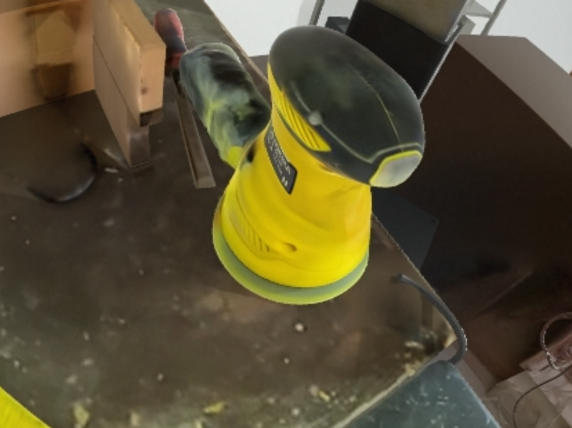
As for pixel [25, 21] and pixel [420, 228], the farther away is pixel [420, 228].
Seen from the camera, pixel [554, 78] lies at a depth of 0.928 metres.
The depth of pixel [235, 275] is 0.269 metres.
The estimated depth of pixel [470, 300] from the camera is 1.075 metres.
